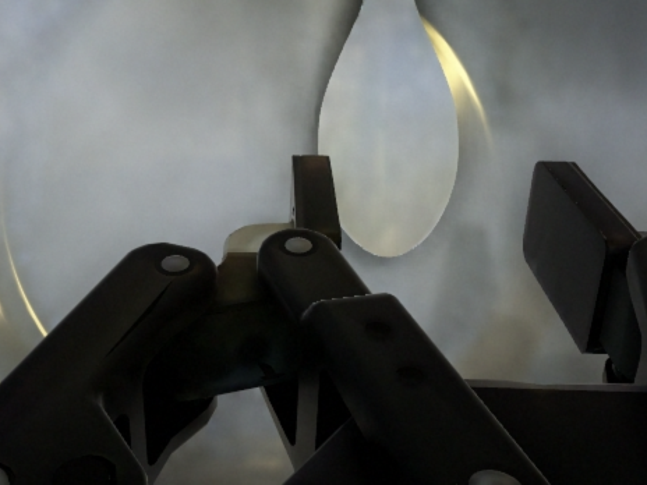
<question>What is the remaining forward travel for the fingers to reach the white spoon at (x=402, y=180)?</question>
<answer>0.026 m</answer>
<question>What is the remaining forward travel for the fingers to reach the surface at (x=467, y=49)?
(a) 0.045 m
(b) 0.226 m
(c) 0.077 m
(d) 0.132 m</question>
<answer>(a)</answer>
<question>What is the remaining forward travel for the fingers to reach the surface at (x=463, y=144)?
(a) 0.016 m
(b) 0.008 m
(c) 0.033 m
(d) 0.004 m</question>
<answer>(c)</answer>
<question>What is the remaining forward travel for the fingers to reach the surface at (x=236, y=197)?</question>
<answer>0.026 m</answer>
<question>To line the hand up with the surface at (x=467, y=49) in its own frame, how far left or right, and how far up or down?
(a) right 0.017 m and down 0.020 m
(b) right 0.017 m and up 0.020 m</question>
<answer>(b)</answer>
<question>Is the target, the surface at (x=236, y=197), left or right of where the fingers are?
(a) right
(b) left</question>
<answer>(b)</answer>
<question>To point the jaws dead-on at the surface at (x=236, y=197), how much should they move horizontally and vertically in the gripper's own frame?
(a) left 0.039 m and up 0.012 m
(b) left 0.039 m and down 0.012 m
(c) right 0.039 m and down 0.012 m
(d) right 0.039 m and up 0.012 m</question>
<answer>(b)</answer>
